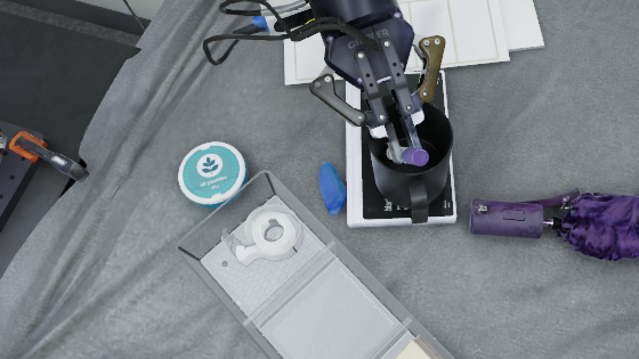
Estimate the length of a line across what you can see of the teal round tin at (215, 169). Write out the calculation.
Actual size ≈ 7.8 cm
Opposite edges: (186, 194), (238, 150)
Size in pixels = √((238 − 186)² + (194 − 150)²) = 68 px
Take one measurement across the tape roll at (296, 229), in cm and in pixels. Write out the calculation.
Actual size ≈ 8.1 cm
Opposite edges: (232, 256), (298, 220)
Size in pixels = √((298 − 232)² + (256 − 220)²) = 75 px
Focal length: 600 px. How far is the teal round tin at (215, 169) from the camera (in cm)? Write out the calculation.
Depth = focal length × actual size / size in pixels = 600 × 7.8 / 68 = 68.8 cm
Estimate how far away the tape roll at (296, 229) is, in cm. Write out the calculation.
Depth = focal length × actual size / size in pixels = 600 × 8.1 / 75 = 64.8 cm
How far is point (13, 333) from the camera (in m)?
0.64
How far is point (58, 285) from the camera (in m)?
0.66
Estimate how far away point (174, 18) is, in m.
0.80
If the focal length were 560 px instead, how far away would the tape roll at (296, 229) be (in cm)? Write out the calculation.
Depth = focal length × actual size / size in pixels = 560 × 8.1 / 75 = 60.5 cm
